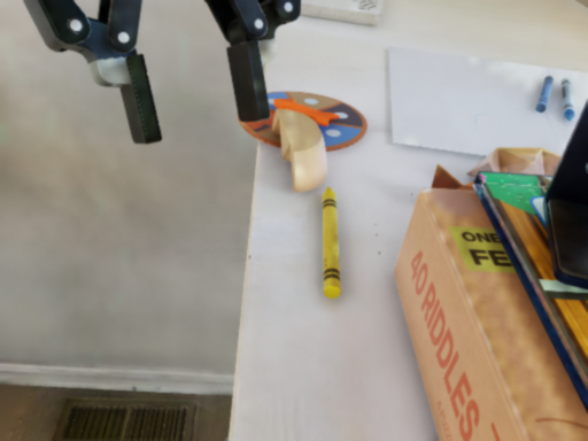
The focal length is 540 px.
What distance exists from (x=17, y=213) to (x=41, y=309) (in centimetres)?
29.4

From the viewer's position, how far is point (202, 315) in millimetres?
1339

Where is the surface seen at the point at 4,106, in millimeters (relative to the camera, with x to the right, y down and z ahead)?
(-541, -213, 1002)

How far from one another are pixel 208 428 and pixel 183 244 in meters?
0.512

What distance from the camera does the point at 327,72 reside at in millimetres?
490

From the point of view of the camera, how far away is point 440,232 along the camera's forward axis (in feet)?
0.710

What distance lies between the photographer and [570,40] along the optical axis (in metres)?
0.647

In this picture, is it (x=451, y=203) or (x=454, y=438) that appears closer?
(x=454, y=438)

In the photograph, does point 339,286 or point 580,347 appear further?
point 339,286

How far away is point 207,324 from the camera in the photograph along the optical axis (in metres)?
1.358

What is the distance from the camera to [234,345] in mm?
1406

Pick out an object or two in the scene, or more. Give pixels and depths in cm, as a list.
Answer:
- cardboard game box [520, 379]: 16.0 cm
- picture book [508, 213]: 21.6 cm
- blue drawing stick [547, 91]: 47.6 cm
- light blue crayon [566, 98]: 46.8 cm
- yellow crayon [327, 234]: 28.2 cm

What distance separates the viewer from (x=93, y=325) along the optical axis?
1.358 m

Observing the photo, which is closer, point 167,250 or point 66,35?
point 66,35

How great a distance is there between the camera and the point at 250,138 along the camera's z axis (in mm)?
1046

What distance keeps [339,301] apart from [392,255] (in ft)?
0.158

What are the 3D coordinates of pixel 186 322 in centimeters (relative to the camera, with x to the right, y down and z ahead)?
(-27.1, 25.6, 135.3)

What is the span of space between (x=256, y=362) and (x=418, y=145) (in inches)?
8.85
